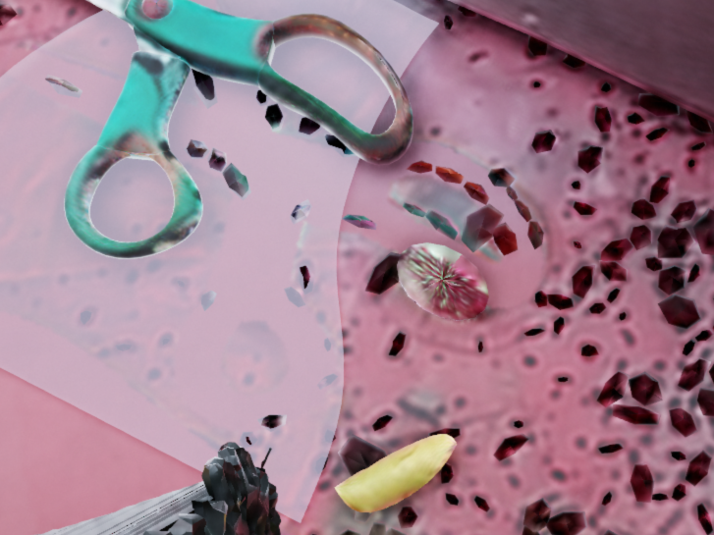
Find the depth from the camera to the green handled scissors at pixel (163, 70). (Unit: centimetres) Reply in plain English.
It's 26.6 centimetres away.
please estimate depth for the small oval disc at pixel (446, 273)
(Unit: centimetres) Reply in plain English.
That's 24.7 centimetres.
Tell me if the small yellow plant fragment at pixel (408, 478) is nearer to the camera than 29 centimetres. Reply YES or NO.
YES
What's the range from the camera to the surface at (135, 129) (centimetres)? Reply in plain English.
It's roughly 26.1 centimetres from the lens.
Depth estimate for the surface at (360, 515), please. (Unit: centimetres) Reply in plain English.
The depth is 23.3 centimetres.
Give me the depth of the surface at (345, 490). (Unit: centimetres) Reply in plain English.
The camera is 23.4 centimetres from the surface at (345, 490).
